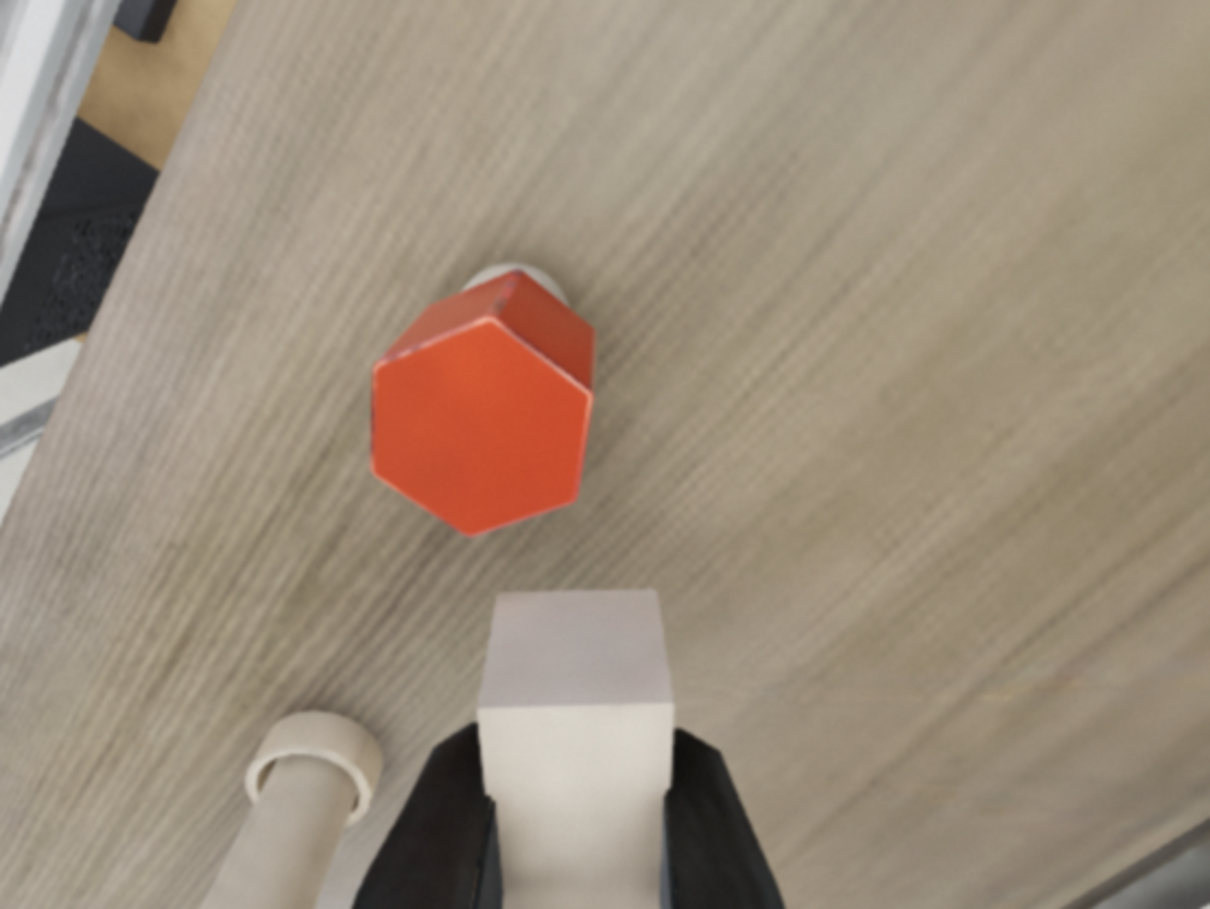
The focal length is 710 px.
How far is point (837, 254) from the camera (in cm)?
18.7
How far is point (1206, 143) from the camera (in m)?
0.17
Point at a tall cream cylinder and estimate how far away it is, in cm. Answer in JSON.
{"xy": [287, 890], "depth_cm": 20.3}
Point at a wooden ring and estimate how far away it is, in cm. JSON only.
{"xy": [330, 735], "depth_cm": 24.4}
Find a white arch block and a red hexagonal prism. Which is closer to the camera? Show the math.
White arch block: at (595, 698), depth ≈ 10.8 cm
Red hexagonal prism: at (453, 435), depth ≈ 12.9 cm
Depths: 10.8 < 12.9
Closer to the camera: white arch block
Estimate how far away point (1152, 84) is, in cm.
17.0
